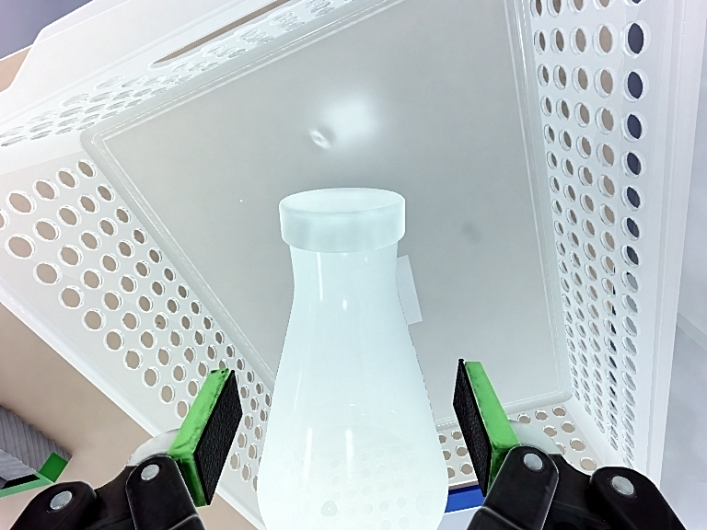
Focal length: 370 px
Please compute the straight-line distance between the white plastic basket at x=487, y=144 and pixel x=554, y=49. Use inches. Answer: 1.7
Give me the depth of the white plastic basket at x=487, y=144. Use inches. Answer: 6.6
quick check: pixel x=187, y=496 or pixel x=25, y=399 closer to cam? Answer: pixel x=187, y=496
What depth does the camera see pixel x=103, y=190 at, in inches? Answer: 7.1
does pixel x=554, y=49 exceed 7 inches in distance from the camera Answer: no
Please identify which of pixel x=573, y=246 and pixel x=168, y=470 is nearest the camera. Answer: pixel x=168, y=470
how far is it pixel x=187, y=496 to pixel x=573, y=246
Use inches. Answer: 7.0
